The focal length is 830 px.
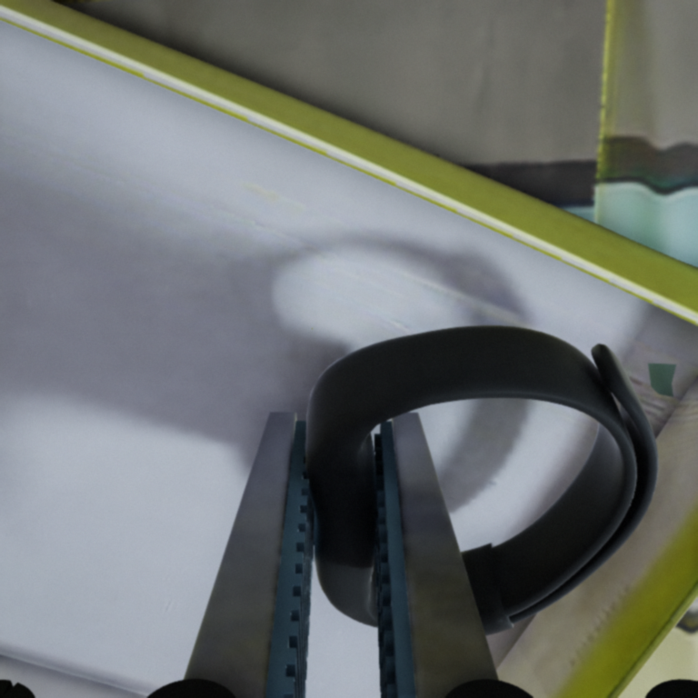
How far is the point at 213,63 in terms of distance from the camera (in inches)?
5.46

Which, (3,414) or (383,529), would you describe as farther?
(3,414)

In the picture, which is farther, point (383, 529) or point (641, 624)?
point (641, 624)

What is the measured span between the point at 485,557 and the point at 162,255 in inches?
3.36

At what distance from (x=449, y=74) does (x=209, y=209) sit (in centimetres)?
4.8

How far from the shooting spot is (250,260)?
0.502ft

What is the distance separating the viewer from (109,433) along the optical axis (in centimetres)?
17.0

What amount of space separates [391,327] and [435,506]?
4.8cm

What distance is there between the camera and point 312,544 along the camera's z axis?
0.139 meters

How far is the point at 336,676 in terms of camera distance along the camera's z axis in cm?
20.1

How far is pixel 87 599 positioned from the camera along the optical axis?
7.49 inches

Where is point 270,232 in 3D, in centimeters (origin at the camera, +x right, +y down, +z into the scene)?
(-1.4, -2.1, 15.1)

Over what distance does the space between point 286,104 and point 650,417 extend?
0.315 ft

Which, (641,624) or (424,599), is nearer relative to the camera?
(424,599)

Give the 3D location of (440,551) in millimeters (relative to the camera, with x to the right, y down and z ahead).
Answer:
(12, 27, 111)

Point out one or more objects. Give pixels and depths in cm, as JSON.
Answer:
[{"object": "black fitness band", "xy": [616, 484], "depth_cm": 13.5}]

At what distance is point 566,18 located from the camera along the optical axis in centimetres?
13.6

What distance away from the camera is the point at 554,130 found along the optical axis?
0.471ft
